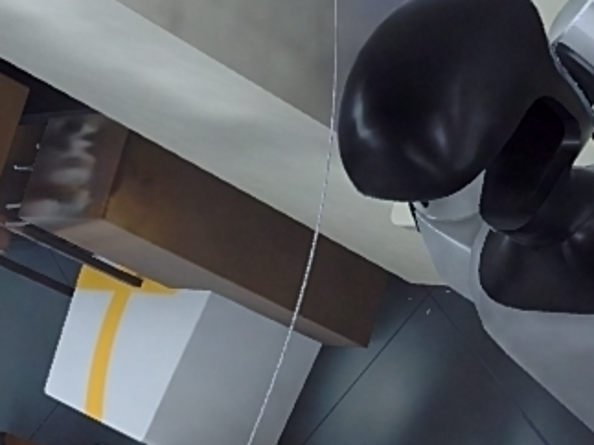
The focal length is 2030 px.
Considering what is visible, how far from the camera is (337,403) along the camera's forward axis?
2.972 meters

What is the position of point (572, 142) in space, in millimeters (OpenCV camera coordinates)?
(160, -47, 1185)

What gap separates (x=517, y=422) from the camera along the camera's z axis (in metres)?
2.723

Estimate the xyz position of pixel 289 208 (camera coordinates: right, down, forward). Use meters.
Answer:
(-0.010, -0.019, 2.749)

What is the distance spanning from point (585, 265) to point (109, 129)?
1563mm

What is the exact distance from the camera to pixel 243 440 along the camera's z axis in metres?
2.985

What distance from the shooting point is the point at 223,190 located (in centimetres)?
277.7

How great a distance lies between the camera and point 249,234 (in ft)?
9.221

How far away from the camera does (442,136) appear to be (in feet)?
3.619

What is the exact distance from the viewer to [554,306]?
4.012 feet

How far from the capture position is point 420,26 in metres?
1.126

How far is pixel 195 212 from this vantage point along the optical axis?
274.4cm

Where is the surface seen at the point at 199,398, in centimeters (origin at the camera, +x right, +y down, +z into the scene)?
(-14.0, 25.1, 291.7)
